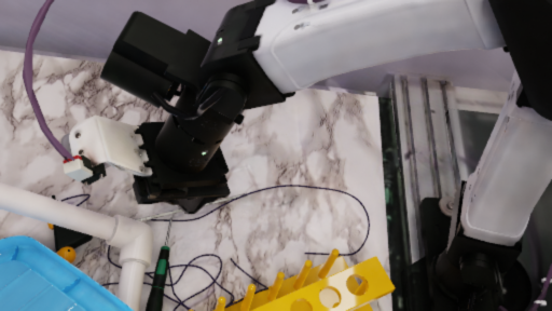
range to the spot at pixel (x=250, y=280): 70.9 centimeters
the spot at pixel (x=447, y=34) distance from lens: 40.8 centimeters
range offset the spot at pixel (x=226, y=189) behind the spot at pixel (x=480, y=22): 27.0 centimeters
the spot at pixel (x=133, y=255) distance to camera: 66.5 centimeters
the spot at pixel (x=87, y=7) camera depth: 81.3 centimeters
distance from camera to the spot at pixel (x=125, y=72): 53.7 centimeters
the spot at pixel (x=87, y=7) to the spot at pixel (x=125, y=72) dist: 32.3 centimeters
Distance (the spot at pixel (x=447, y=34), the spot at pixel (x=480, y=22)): 2.6 centimeters
